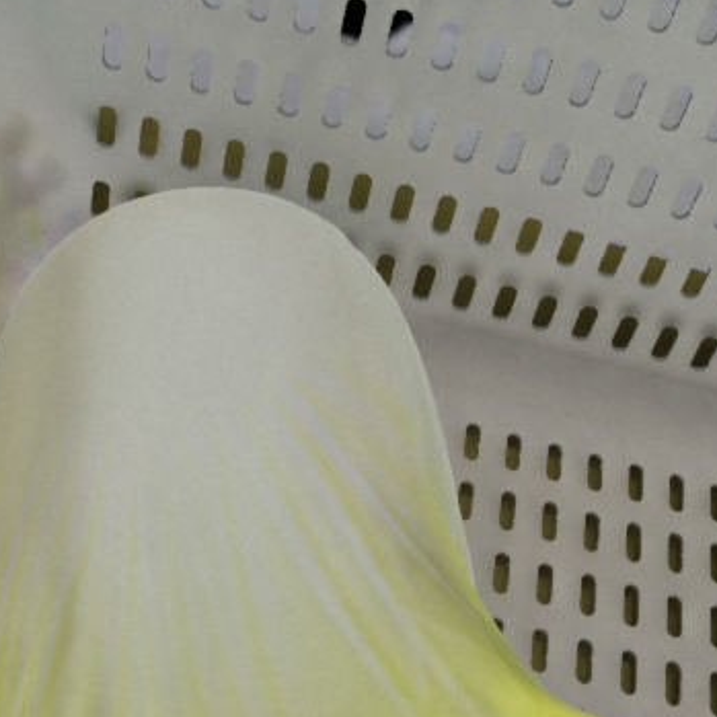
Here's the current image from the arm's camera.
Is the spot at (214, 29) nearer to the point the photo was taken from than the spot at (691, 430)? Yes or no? yes
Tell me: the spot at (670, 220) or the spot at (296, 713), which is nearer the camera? the spot at (296, 713)
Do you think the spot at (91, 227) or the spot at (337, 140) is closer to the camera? the spot at (91, 227)
